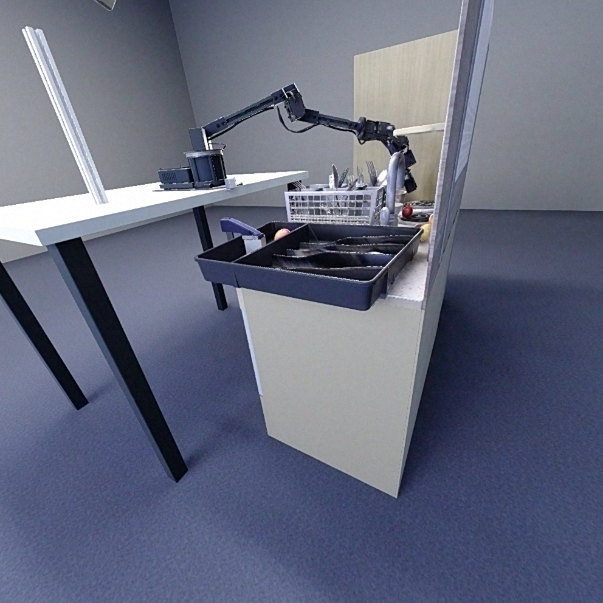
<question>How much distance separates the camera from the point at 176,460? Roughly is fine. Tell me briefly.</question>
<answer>Its depth is about 75 centimetres.</answer>
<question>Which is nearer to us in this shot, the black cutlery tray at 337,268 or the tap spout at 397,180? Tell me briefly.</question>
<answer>The black cutlery tray is nearer the lens.</answer>
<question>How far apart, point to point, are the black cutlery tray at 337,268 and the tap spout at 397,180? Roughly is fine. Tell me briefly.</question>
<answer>About 39 centimetres apart.</answer>
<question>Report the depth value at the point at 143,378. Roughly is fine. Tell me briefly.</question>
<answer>The point at 143,378 sits about 62 centimetres away.</answer>
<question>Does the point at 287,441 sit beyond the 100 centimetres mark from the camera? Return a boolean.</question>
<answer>False</answer>
